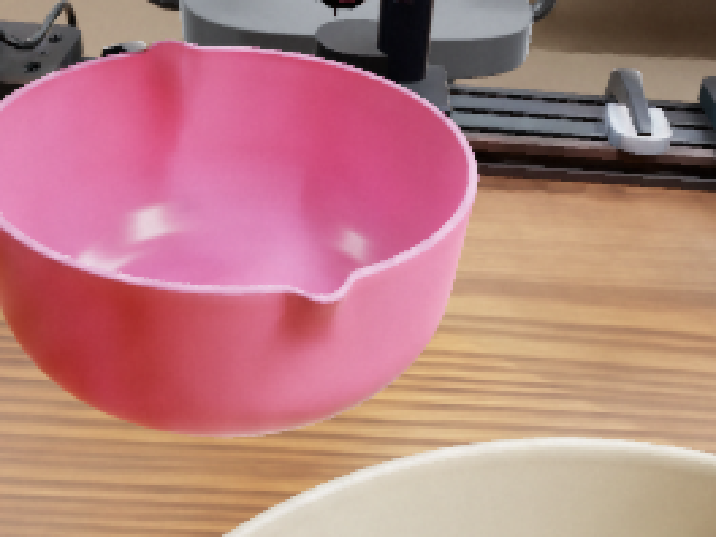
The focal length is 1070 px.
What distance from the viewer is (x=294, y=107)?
0.19 metres

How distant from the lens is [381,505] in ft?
0.58

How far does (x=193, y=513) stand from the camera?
1.017ft

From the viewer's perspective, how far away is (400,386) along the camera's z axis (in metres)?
0.36

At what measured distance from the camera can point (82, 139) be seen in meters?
0.18

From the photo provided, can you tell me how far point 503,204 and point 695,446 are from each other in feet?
0.53

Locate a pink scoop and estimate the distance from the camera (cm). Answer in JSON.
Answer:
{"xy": [299, 283], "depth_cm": 19.0}

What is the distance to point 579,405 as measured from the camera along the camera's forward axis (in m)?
0.36

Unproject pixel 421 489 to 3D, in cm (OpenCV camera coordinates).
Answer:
(1.1, 3.7, 18.0)

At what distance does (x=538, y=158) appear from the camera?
0.49m

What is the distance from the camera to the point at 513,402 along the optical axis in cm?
35.6

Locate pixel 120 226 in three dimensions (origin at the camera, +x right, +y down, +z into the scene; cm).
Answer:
(-4.1, -0.7, 19.3)
